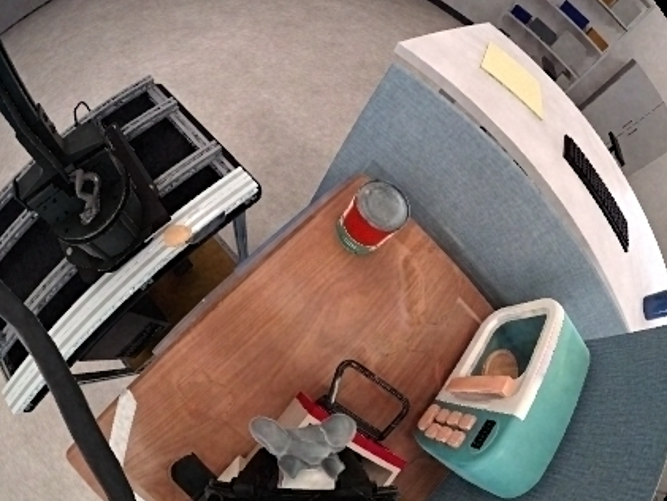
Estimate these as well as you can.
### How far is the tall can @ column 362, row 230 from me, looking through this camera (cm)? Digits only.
31.2

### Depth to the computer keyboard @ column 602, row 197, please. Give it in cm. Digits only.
52.5

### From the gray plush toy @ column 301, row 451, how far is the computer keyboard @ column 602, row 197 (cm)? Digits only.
87.1

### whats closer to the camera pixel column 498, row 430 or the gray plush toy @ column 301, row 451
gray plush toy @ column 301, row 451

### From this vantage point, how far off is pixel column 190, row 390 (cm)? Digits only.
26.5

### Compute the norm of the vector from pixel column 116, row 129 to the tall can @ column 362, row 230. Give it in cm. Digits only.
37.5

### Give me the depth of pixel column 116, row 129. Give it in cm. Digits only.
30.8

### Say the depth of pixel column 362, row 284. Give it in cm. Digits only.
35.7

